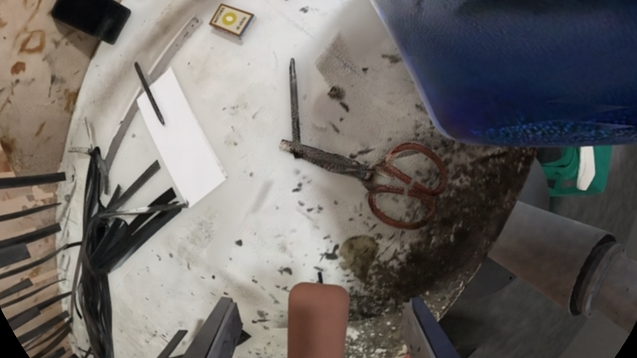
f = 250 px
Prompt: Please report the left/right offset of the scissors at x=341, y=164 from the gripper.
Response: 0.021m right

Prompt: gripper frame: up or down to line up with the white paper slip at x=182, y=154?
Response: up

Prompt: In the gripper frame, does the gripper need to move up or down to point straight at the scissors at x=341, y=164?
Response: up

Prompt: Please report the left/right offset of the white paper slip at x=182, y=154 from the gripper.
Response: 0.184m left

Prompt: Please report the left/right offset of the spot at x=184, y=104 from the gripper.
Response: 0.183m left

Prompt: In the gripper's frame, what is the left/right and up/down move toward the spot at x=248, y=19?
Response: 0.091m left, 0.200m up

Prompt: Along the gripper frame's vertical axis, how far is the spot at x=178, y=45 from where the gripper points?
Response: 0.185m up

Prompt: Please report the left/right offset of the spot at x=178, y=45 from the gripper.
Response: 0.206m left

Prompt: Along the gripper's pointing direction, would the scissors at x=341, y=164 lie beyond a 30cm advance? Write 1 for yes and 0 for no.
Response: 0

